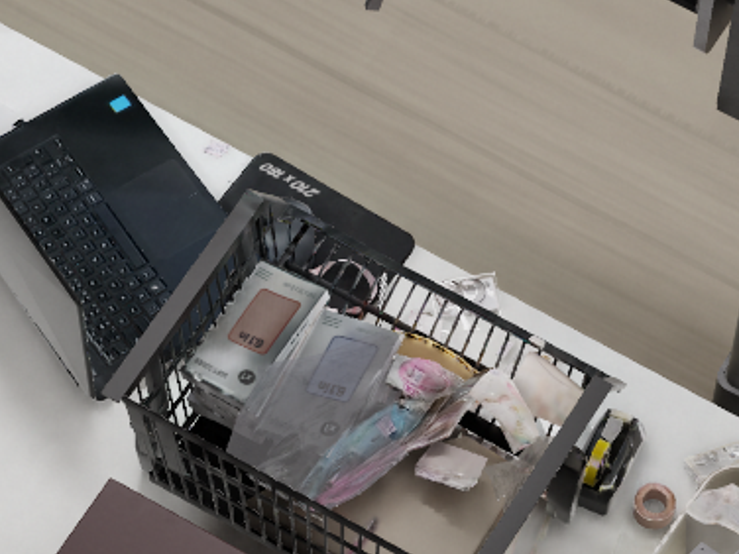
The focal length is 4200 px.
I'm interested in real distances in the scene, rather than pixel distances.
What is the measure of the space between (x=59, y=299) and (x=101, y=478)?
0.753 ft

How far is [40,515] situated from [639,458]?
655mm

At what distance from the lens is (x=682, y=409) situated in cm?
461.8

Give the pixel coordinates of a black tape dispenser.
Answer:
(610,452)

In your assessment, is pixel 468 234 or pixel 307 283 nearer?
pixel 307 283

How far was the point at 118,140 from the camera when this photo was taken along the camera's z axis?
15.567 ft

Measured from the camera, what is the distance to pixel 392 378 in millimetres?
4453

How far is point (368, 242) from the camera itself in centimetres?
470.7

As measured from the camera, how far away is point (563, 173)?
607.1 cm

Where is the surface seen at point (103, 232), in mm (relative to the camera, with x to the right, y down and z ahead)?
(-297, -49, 4687)

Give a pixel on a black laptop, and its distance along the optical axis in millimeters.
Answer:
[75,183], 4717 millimeters

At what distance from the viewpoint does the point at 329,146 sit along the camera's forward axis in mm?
6085

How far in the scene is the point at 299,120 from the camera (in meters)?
6.105

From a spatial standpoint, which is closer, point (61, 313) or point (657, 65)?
point (61, 313)

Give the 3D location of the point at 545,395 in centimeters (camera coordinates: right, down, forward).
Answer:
(18.7, 12.7, 447.6)

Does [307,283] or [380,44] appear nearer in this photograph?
[307,283]

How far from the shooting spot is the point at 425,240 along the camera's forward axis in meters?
6.013

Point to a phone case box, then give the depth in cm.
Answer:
(225, 374), 443.4 cm

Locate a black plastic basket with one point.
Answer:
(154, 415)

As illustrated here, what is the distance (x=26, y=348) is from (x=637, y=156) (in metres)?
1.661

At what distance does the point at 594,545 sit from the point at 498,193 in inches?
61.90
